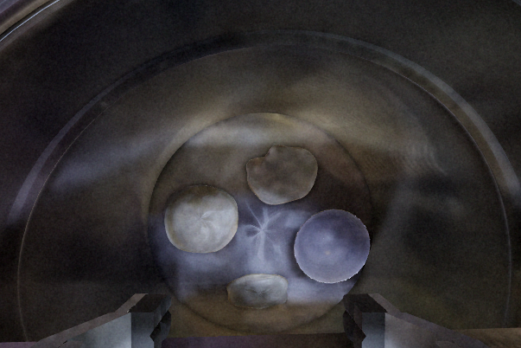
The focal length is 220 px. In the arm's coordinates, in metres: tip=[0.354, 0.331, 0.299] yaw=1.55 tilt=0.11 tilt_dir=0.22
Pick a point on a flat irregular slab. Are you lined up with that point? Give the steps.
Flat irregular slab: pixel (274, 182)
Going straight down, the gripper lands at: (248, 196)
Offset right in the picture ≈ 0.049 m
Offset up in the picture ≈ 0.029 m
Picture right, in the arm's axes = (cos(yaw), sin(yaw)) = (cos(1.55), sin(1.55)) = (0.021, 1.000)
Picture up, in the arm's axes = (-sin(yaw), cos(yaw)) = (-1.000, 0.021)
Move = offset right * picture right + offset up * picture up = 0.049 * (0.021, 1.000) + 0.029 * (-1.000, 0.021) = (-0.028, 0.050) m
Goal = tip + move = (0.354, 0.331) + (-0.028, 0.050) = (0.326, 0.381) m
Length of the move = sqrt((-0.028)^2 + 0.050^2) = 0.057 m
Lined up (within 0.02 m)? 0.057 >= 0.02, so no
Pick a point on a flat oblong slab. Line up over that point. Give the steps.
Flat oblong slab: pixel (260, 286)
Going straight down, the gripper lands at: (248, 196)
Offset right in the picture ≈ 0.023 m
Offset up in the picture ≈ -0.187 m
Picture right, in the arm's axes = (cos(yaw), sin(yaw)) = (cos(1.55), sin(1.55)) = (0.021, 1.000)
Picture up, in the arm's axes = (-sin(yaw), cos(yaw)) = (-1.000, 0.021)
Move = offset right * picture right + offset up * picture up = 0.023 * (0.021, 1.000) + (-0.187) * (-1.000, 0.021) = (0.187, 0.019) m
Goal = tip + move = (0.354, 0.331) + (0.187, 0.019) = (0.541, 0.350) m
Length of the move = sqrt(0.187^2 + 0.019^2) = 0.188 m
Lined up before moving (within 0.02 m)? 0.188 >= 0.02, so no
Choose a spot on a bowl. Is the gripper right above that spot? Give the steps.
Bowl: pixel (344, 245)
Going straight down, the gripper lands at: (248, 196)
Offset right in the picture ≈ 0.194 m
Offset up in the picture ≈ -0.101 m
Picture right, in the arm's axes = (cos(yaw), sin(yaw)) = (cos(1.55), sin(1.55)) = (0.021, 1.000)
Picture up, in the arm's axes = (-sin(yaw), cos(yaw)) = (-1.000, 0.021)
Move = offset right * picture right + offset up * picture up = 0.194 * (0.021, 1.000) + (-0.101) * (-1.000, 0.021) = (0.105, 0.192) m
Goal = tip + move = (0.354, 0.331) + (0.105, 0.192) = (0.459, 0.523) m
Length of the move = sqrt(0.105^2 + 0.192^2) = 0.219 m
Lined up (within 0.02 m)? 0.219 >= 0.02, so no
